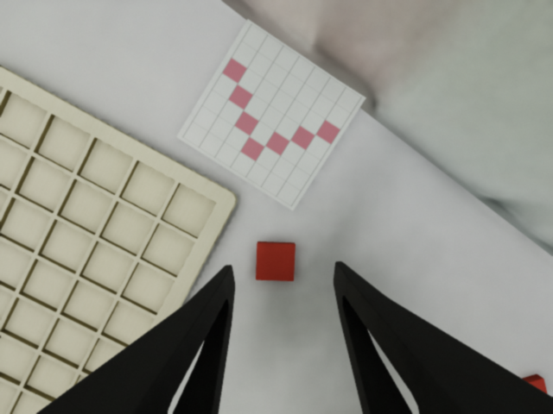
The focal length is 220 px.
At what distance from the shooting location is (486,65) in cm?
9.1

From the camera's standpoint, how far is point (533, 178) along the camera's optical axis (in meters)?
0.113

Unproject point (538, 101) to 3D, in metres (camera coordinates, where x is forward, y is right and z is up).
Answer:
(0.088, 0.102, 0.041)

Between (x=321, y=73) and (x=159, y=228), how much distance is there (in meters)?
0.146

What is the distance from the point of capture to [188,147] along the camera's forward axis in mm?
149

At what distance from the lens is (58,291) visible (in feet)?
0.491

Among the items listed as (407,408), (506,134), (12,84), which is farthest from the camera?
(12,84)

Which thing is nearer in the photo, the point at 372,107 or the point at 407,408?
the point at 407,408

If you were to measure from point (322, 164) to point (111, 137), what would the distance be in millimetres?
135

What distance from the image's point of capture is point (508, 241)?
15.6 centimetres

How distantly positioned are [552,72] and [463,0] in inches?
1.62

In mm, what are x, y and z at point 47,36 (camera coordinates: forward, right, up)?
(143, -145, 109)

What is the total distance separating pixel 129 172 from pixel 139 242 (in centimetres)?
4.6

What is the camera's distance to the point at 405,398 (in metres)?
0.163

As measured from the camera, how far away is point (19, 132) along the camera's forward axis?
142 millimetres

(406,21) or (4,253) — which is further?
(4,253)

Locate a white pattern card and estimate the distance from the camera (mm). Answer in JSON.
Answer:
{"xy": [295, 121], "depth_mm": 146}

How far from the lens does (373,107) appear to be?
15.8cm
